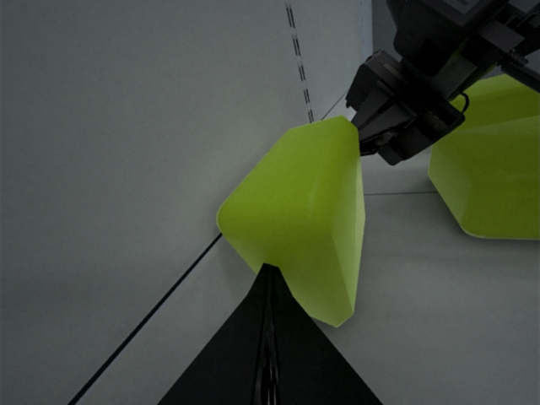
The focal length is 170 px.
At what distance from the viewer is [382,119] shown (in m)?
0.148

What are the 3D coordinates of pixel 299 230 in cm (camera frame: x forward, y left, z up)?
(6.5, -1.1, -1.1)

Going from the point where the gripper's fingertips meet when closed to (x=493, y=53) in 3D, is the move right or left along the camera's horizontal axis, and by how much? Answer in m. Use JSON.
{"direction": "right", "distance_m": 0.128}

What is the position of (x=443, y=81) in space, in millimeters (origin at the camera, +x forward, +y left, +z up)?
(138, -144, 100)

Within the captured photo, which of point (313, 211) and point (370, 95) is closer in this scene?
point (313, 211)

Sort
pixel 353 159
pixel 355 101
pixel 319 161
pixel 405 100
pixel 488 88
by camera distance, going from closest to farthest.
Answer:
pixel 319 161
pixel 353 159
pixel 405 100
pixel 355 101
pixel 488 88

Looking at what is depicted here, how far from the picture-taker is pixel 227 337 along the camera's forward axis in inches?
1.71

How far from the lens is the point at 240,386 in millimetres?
32

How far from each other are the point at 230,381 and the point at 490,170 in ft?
0.722

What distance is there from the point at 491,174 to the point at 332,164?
148 millimetres

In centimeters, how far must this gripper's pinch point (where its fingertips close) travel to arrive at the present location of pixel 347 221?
5.5

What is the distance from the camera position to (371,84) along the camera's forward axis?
160mm

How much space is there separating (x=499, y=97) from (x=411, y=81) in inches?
9.18

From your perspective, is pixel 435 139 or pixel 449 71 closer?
pixel 449 71

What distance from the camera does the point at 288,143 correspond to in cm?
12.5

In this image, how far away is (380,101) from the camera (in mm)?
149

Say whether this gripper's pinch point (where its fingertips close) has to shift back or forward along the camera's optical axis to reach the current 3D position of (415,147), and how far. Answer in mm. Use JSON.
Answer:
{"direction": "forward", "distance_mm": 70}

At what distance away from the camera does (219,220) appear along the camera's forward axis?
3.53 inches

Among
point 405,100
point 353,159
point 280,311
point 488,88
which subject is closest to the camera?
point 280,311

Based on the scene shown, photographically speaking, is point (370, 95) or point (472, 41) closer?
point (472, 41)

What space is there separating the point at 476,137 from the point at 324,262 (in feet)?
0.766

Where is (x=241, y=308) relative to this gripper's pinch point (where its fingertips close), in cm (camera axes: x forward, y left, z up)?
(-4.1, 0.9, 0.5)

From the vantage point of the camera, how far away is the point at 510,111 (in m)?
0.241

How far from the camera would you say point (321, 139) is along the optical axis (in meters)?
0.106

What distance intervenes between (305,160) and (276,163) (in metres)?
0.021

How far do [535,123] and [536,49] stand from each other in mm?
70

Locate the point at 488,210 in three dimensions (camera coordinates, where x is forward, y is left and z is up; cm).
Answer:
(13.6, -17.9, -0.7)
